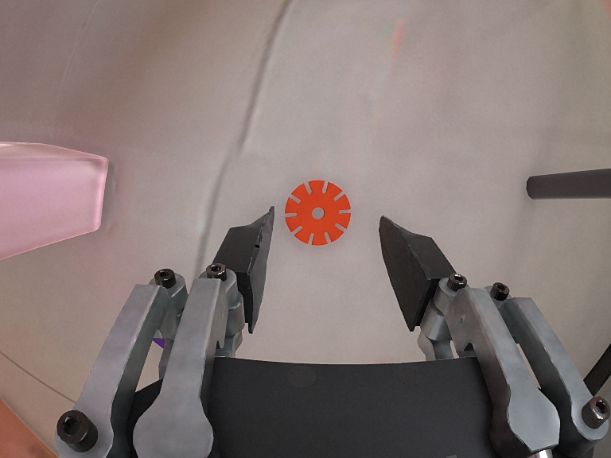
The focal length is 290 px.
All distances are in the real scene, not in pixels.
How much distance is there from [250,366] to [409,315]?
5.6 centimetres

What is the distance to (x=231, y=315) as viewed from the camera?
70 millimetres

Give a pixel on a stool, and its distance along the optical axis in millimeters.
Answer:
(555, 187), 122 millimeters

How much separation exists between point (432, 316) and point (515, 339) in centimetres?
2.5

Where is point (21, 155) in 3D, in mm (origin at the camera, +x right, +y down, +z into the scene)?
(-116, -30, 76)

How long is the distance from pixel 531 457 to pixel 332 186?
5.17 inches

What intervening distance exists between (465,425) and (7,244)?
0.150 metres

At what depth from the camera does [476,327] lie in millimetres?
50

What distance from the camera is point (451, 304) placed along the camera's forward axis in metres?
0.065

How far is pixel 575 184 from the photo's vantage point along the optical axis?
0.107m

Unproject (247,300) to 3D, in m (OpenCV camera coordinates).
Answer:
(-0.017, 0.020, 0.080)

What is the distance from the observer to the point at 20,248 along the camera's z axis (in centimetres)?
7.8

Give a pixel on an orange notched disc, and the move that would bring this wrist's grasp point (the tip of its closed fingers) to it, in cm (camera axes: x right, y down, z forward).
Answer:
[300,207], offset (-1.2, -0.5, 0.8)

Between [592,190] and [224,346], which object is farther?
[592,190]

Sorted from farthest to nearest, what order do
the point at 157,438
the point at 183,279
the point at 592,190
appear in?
the point at 592,190 > the point at 183,279 > the point at 157,438

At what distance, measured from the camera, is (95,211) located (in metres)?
0.126

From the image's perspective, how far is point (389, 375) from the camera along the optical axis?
45 millimetres

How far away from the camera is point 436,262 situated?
8.3 cm

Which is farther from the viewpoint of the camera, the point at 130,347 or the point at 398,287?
the point at 398,287
